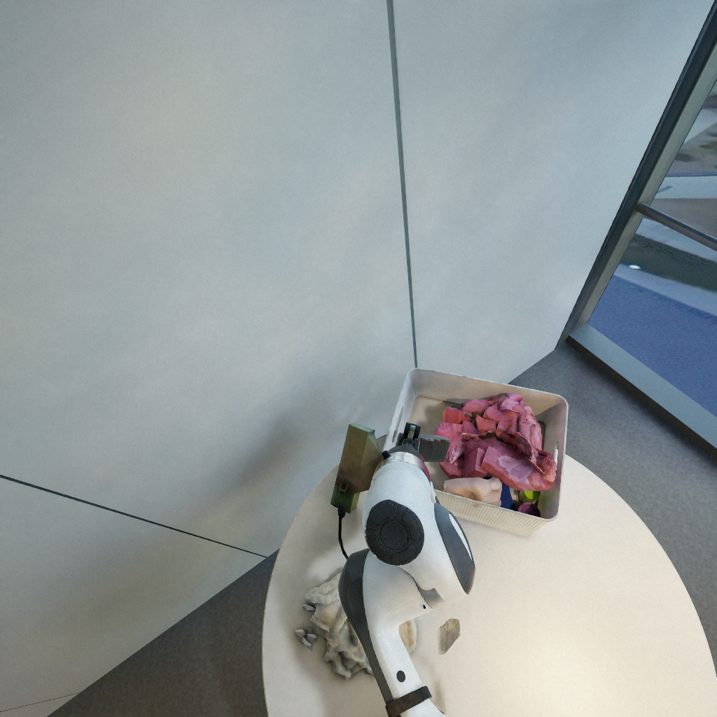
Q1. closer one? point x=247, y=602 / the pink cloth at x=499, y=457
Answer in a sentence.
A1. The pink cloth at x=499, y=457 is closer.

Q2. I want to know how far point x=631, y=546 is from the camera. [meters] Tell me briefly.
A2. Around 0.875m.

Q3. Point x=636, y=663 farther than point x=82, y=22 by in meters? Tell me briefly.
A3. 0.341m, approximately.

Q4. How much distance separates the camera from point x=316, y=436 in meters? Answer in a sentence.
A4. The depth is 1.404m.

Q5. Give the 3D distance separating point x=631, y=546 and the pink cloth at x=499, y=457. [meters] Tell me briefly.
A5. 0.358m or so.

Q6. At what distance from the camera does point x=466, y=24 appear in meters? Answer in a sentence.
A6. It's 0.678m away.

